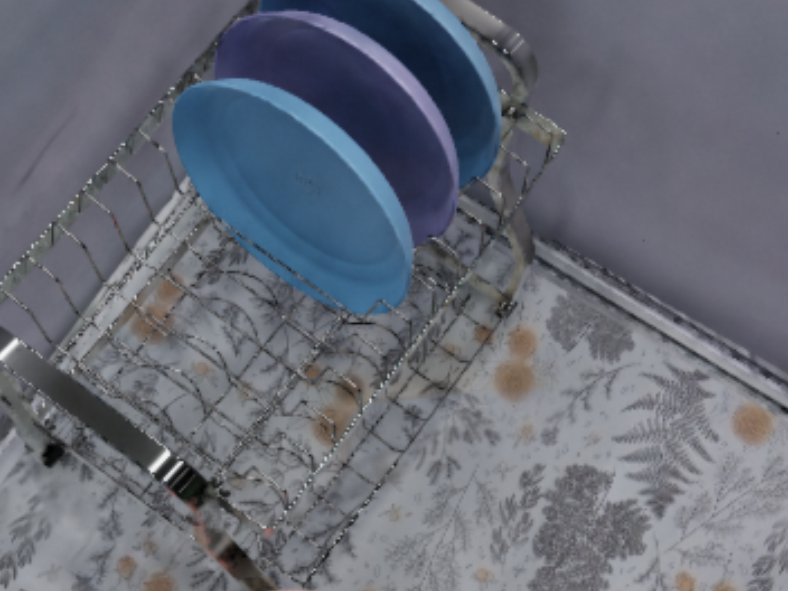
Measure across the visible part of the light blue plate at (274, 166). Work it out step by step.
Physical size: about 19.8 cm
Edge pixels: (190, 85), (405, 299)
Size in pixels = sqrt((405 - 190)^2 + (299 - 85)^2) = 303 px
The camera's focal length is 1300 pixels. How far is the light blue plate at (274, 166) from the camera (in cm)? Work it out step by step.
Distance = focal length * physical size / size in pixels = 1300 * 19.8 / 303 = 85.0 cm
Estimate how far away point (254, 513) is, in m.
1.221
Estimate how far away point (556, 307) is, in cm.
130.8
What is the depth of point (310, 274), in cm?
95.1
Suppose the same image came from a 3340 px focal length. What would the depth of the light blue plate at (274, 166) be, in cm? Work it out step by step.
Distance = focal length * physical size / size in pixels = 3340 * 19.8 / 303 = 218.3 cm
